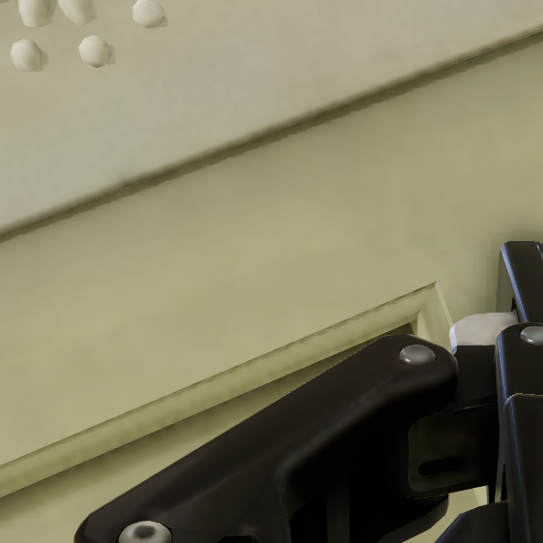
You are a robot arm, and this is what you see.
From where the picture was taken, the surface at <105, 481> is about 172 millimeters away.
The range from the camera to the surface at <102, 130> is 159 millimeters.
The actual distance between the surface at <391, 208> and the surface at <184, 140> is close to 41 millimeters.
The surface at <482, 219> and the surface at <38, 53> sit about 88 millimeters from each other.
The segment joining the surface at <105, 481> and the surface at <169, 10> has a length of 90 millimeters.
From the viewpoint of this photo, the surface at <391, 208> is 167 millimeters away.
